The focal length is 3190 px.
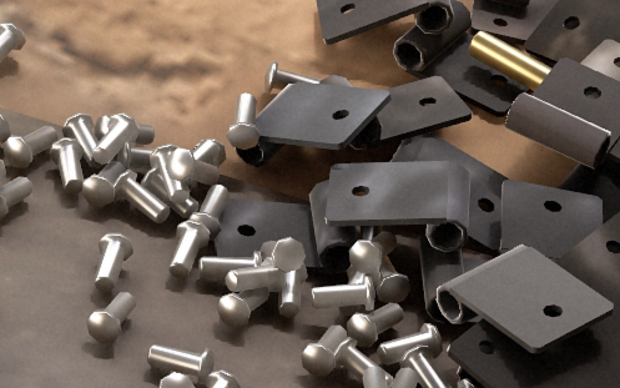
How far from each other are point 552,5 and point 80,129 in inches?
4.48

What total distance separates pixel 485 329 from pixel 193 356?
0.050 metres

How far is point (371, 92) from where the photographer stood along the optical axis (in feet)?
1.978

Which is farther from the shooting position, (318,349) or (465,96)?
(465,96)

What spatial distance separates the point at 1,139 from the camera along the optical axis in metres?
0.595

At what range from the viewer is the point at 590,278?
0.561m

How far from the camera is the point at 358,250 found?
573 millimetres

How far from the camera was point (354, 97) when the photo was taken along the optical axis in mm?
603

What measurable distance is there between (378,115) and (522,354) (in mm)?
83

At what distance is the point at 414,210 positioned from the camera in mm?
578

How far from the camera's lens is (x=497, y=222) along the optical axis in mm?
599

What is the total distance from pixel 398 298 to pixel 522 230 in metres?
0.028

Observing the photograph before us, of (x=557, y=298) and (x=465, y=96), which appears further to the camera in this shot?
(x=465, y=96)

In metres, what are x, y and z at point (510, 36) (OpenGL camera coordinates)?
(0.041, 0.032, -0.644)

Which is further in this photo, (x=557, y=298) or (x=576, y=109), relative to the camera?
(x=576, y=109)

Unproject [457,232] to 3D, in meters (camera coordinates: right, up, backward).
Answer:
(0.027, -0.007, -0.581)

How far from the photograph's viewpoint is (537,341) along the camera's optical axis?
21.30 inches
